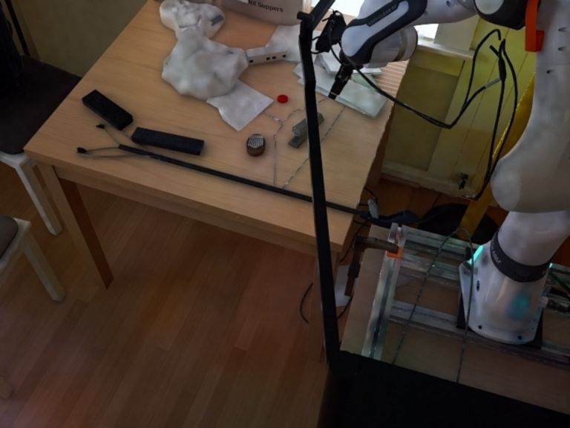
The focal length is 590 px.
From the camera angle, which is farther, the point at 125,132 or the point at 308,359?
the point at 308,359

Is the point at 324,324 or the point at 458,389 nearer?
the point at 324,324

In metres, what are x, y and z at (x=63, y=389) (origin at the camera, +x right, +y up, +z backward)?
(-0.737, -0.584, -1.957)

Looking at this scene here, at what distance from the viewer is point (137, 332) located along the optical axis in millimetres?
2084

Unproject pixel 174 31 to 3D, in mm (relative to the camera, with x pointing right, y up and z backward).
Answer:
(-359, 590, -1904)

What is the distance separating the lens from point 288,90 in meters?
1.748

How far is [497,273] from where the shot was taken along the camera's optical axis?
117.4cm

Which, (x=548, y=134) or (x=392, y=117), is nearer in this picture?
(x=548, y=134)

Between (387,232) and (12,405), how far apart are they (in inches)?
54.13

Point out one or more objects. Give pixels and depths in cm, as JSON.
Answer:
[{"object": "chair", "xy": [21, 238], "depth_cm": 177.8}, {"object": "brown thumb piano", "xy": [256, 140], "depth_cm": 159.1}, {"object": "long black remote", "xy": [145, 139], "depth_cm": 157.9}, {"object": "white napkin", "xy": [242, 111], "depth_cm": 168.9}]

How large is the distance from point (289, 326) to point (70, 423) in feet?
2.580

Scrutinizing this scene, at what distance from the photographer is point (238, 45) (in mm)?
1868

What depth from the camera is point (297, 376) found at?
2.001 m

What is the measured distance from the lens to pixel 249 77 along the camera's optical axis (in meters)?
1.778

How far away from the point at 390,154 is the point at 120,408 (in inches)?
56.17

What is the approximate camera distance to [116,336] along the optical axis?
207.4cm

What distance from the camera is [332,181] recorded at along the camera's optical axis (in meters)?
1.542

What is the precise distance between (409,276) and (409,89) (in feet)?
3.457
